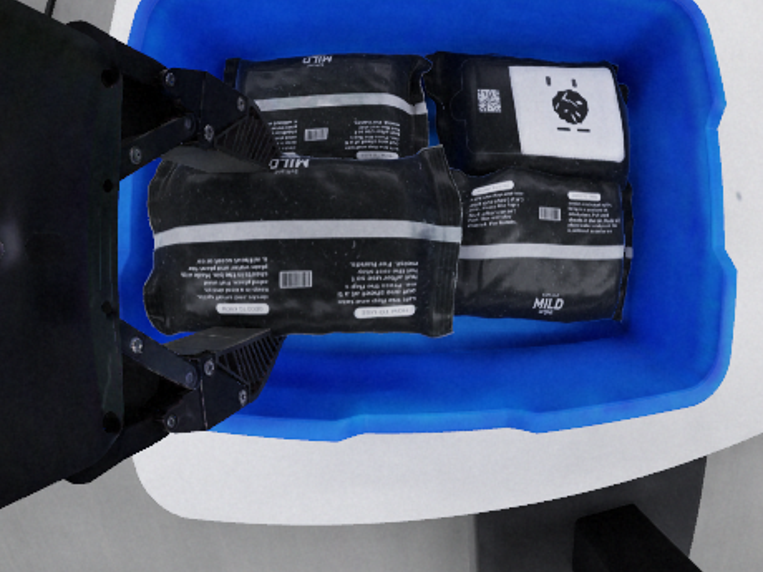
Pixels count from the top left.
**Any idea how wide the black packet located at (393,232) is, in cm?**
7.1

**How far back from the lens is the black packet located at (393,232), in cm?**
16.7

